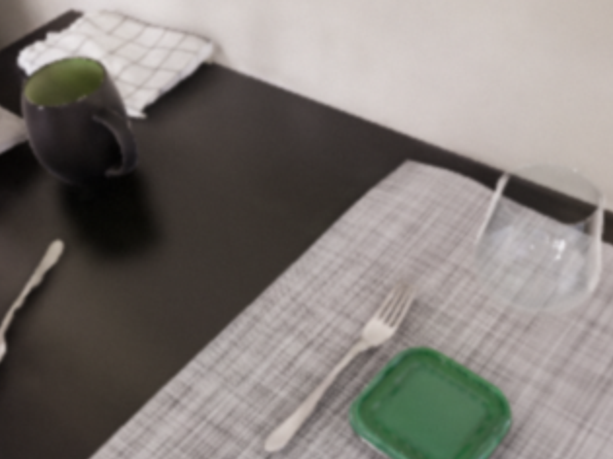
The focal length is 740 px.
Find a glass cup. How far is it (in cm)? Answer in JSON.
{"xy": [549, 199], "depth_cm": 56.9}
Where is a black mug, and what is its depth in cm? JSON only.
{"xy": [65, 139], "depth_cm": 71.4}
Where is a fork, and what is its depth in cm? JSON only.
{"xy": [376, 337], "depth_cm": 58.4}
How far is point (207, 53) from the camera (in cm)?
90.6
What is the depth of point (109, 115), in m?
0.705
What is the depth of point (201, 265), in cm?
67.3
